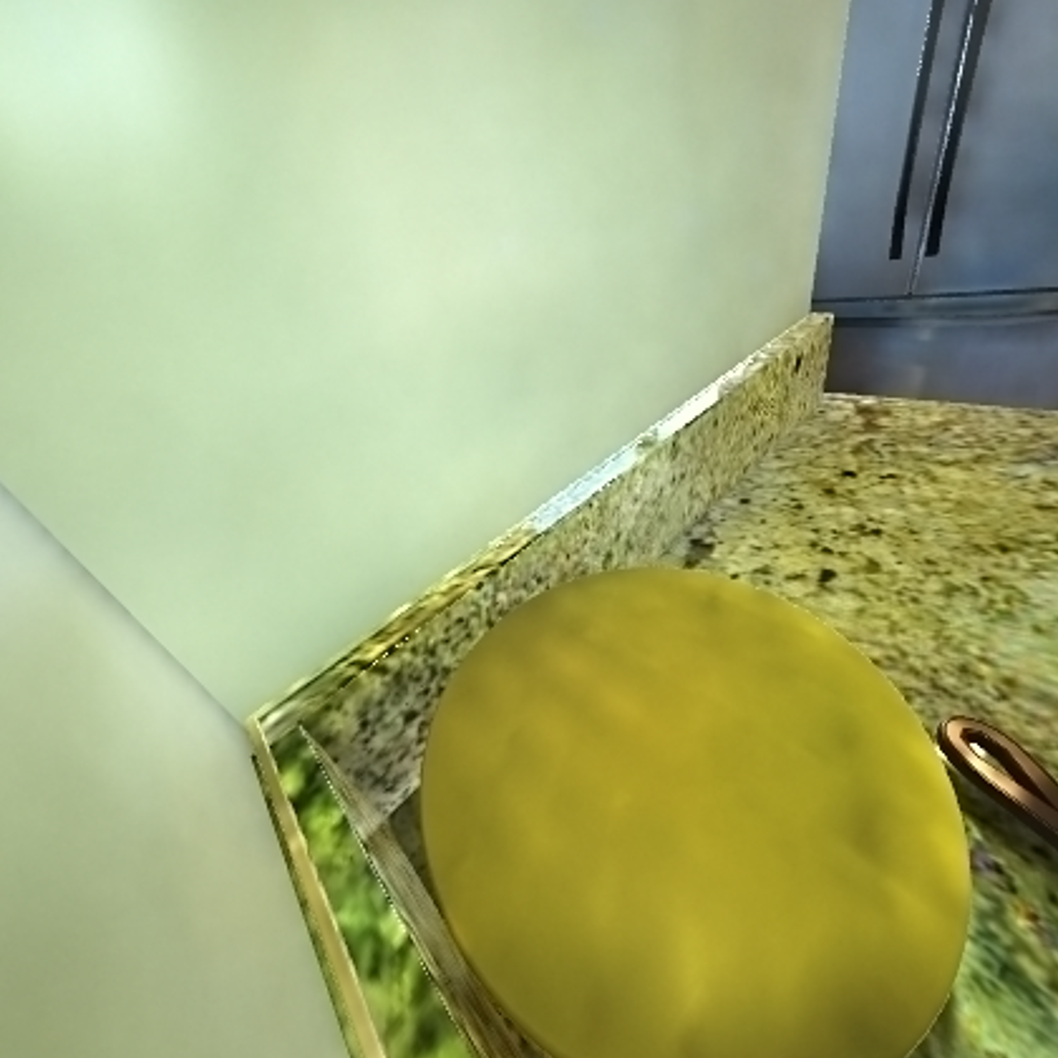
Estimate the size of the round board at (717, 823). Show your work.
Real size ≈ 17.1 cm
Opposite edges: (516, 1025), (876, 665)
Apparent size = √((876 − 516)² + (1025 − 665)²) = 509 px
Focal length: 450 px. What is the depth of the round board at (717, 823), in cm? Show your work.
Depth = focal length × real size / apparent size = 450 × 17.1 / 509 = 15.1 cm
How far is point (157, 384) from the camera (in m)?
0.158
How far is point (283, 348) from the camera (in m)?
0.179
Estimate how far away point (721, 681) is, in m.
0.189
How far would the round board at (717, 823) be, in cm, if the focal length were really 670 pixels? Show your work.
Depth = focal length × real size / apparent size = 670 × 17.1 / 509 = 22.5 cm
